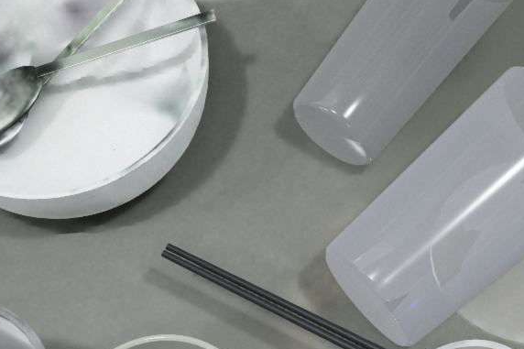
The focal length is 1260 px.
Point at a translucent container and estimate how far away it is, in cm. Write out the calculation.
Location: (495, 177)
Endpoints: (420, 155), (520, 261)
Span in pixels = √((520 - 420)² + (261 - 155)²) = 146 px
Real span ≈ 7.3 cm
Depth = focal length × real span / span in pixels = 1260 × 7.3 / 146 = 63.0 cm
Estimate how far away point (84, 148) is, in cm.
72.2
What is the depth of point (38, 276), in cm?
69.3
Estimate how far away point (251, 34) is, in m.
0.750
